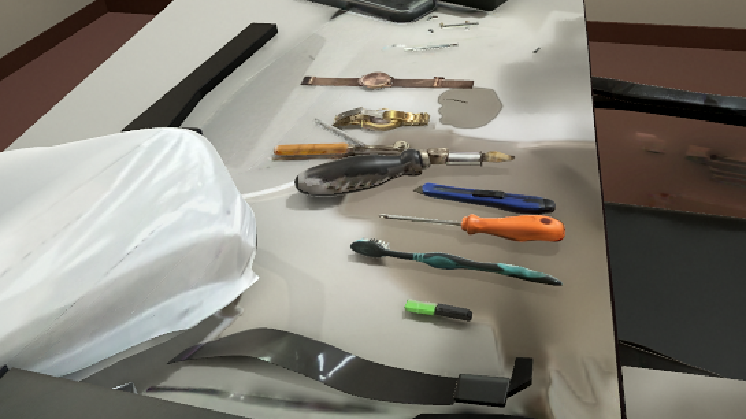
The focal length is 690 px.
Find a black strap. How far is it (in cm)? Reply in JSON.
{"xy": [373, 378], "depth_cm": 51.2}
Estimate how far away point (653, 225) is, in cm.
105.4
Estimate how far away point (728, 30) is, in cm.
239.0
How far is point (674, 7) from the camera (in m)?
2.425
